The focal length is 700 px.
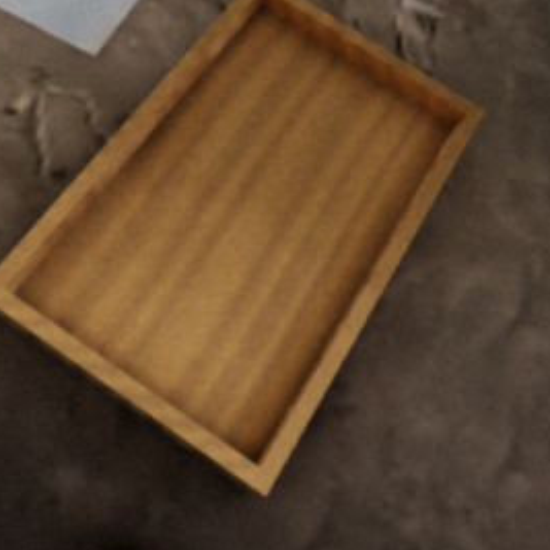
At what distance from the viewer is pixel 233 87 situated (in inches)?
14.86

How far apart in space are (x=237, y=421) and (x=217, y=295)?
0.058m

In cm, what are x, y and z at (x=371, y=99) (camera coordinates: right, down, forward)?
(5.5, -10.0, 39.1)

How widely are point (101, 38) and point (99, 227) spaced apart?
0.377ft

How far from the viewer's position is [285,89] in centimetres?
38.3

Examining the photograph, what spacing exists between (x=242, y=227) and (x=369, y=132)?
9.3 centimetres

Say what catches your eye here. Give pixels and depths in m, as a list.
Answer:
- wooden tray (87, 182): 0.329 m

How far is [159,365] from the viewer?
1.077 ft

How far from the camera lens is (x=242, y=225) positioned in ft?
1.165

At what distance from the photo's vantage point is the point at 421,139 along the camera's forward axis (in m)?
0.389

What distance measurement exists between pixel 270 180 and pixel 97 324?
113 mm

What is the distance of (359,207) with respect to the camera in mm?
370

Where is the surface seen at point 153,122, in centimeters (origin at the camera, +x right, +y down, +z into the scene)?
(-6.3, -7.9, 35.4)

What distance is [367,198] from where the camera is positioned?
37.2 centimetres

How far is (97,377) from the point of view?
305 mm
